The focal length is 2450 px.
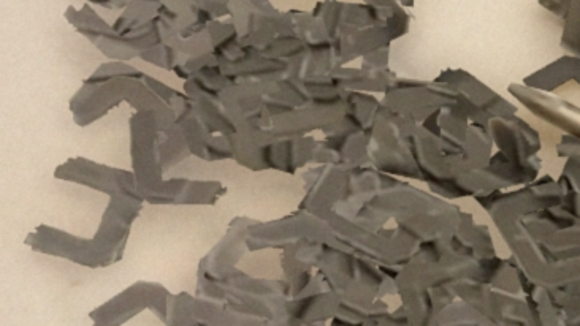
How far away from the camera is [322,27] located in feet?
1.74

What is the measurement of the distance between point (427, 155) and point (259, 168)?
0.117ft

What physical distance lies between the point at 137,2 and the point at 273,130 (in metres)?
0.04

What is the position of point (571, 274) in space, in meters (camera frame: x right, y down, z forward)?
(0.057, 0.023, 0.498)

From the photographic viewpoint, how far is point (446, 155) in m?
0.52

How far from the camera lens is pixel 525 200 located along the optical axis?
0.51m

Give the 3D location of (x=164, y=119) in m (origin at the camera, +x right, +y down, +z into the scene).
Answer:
(-0.027, -0.009, 0.516)

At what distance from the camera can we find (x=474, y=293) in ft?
1.61

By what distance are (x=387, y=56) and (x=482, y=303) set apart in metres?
0.07

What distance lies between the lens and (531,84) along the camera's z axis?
1.782 ft

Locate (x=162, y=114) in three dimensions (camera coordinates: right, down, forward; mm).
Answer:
(-27, -10, 517)

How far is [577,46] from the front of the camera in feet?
1.81

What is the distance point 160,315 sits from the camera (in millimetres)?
486

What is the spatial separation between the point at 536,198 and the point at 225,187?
0.213 ft

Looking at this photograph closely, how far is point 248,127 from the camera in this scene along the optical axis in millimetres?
514

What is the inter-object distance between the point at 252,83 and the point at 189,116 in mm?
17

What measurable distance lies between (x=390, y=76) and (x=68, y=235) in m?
0.09

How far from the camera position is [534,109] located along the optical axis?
52.7 centimetres
